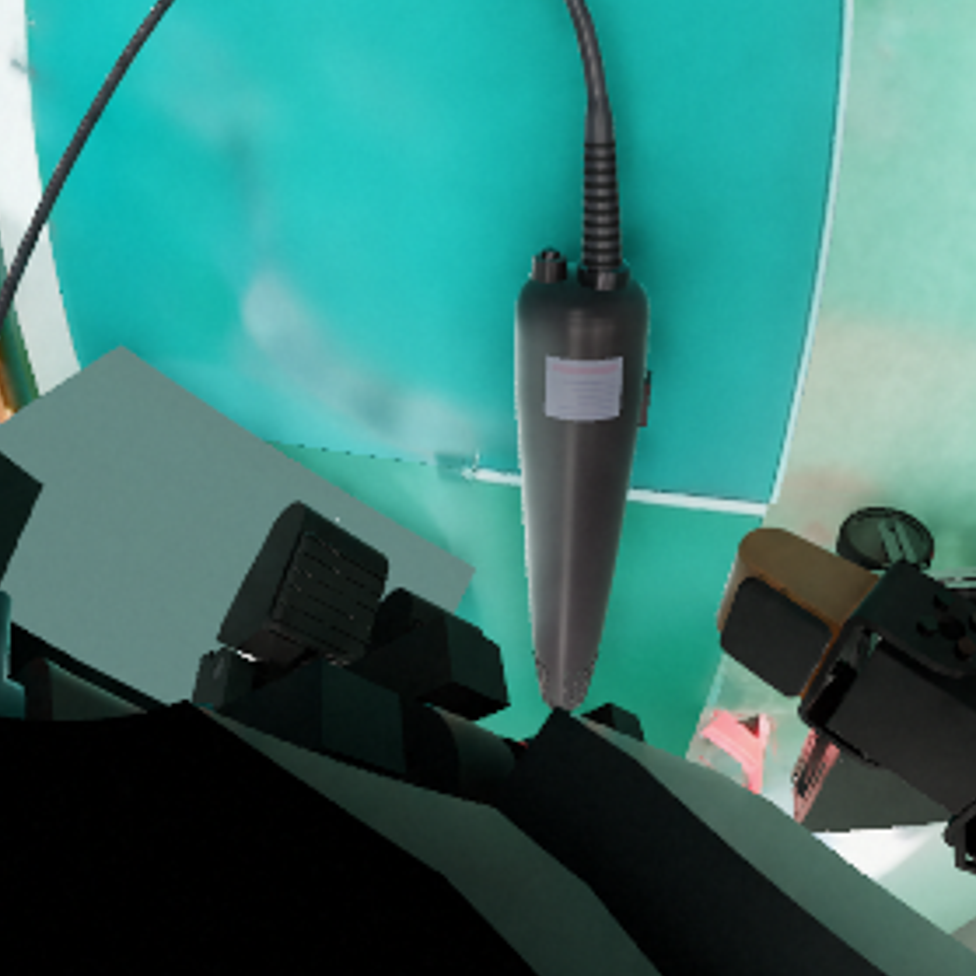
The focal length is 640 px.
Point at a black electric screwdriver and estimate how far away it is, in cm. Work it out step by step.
Position in the image: (568, 557)
Opposite edges: (521, 477), (629, 477)
Size in the image = 629 - 521 = 108 px
Actual size ≈ 3.1 cm
Distance = focal length * actual size / size in the image = 640 * 3.1 / 108 = 18.4 cm
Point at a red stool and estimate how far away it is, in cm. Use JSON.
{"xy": [750, 750], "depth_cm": 119.8}
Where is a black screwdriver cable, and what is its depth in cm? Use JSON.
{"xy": [599, 138], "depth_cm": 14.1}
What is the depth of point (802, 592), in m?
0.11
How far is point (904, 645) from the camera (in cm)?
9.1
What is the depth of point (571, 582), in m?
0.20
